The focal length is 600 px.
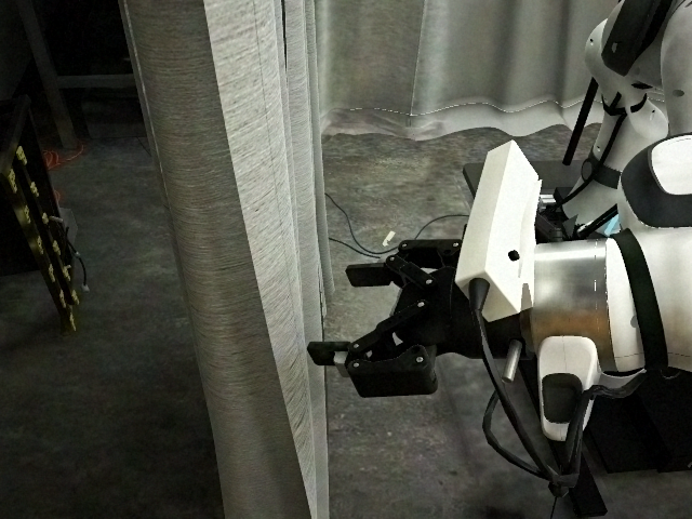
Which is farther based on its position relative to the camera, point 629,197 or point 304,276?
point 304,276

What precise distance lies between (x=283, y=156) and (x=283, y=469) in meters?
0.491

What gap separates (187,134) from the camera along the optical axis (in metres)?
0.464

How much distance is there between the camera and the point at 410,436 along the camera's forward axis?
70.04 inches

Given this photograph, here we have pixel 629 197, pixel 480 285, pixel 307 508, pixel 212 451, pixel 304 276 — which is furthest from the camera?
pixel 212 451

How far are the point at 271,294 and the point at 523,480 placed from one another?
1448 mm

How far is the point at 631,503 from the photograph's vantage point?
165.9 centimetres

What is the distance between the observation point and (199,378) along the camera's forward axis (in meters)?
1.893

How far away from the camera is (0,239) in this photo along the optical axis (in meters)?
2.044

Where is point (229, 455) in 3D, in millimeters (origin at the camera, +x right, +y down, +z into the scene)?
(-145, 246, 751)

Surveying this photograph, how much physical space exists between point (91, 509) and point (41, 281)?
36.55 inches

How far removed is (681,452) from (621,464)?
0.154 metres

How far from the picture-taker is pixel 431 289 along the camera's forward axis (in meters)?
0.455

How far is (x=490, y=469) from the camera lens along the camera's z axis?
1713 millimetres

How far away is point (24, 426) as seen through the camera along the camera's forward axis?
5.729 ft

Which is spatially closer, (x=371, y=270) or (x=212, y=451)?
(x=371, y=270)

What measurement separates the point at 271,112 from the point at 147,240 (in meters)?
2.063

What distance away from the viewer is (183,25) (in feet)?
1.348

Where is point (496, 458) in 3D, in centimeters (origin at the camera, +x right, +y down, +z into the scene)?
(43.7, 57.8, 173.8)

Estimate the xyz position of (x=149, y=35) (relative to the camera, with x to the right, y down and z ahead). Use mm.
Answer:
(-135, -155, 414)

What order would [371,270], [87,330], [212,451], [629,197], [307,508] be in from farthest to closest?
[87,330]
[212,451]
[307,508]
[371,270]
[629,197]

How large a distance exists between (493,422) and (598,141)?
1.006 m

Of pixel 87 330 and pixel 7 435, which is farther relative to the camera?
pixel 87 330
